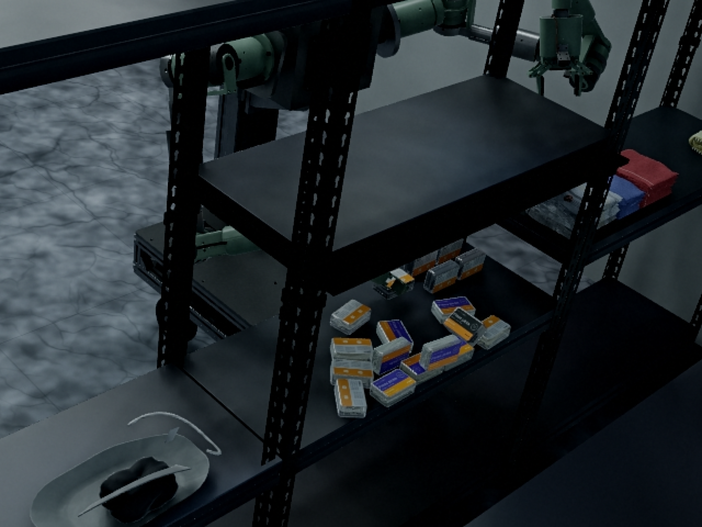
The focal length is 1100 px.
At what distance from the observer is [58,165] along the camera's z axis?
12.962 feet

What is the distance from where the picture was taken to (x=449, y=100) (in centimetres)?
242.6

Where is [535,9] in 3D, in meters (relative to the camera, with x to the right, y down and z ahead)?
(0.610, -0.838, 3.653)

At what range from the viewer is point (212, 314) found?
291.7 centimetres

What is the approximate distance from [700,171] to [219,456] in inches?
64.44

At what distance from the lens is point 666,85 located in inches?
130.23

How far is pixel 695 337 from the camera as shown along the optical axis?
139.55 inches

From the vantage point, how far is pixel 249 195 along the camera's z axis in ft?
6.469

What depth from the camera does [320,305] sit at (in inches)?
75.14

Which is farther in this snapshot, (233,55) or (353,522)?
(353,522)

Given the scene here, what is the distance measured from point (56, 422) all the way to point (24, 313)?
1.228m

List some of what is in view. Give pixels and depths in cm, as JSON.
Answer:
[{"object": "clear floss pick box", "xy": [387, 356], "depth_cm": 231.7}, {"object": "red folded towel", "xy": [640, 171], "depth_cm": 279.6}]

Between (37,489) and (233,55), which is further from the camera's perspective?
(233,55)

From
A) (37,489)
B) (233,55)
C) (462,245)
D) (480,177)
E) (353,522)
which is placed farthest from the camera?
(462,245)

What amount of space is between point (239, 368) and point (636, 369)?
1488 mm

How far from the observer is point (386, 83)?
4251mm

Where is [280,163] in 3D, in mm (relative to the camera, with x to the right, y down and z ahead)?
(-134, -190, 2087)

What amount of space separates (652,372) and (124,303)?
1.642m
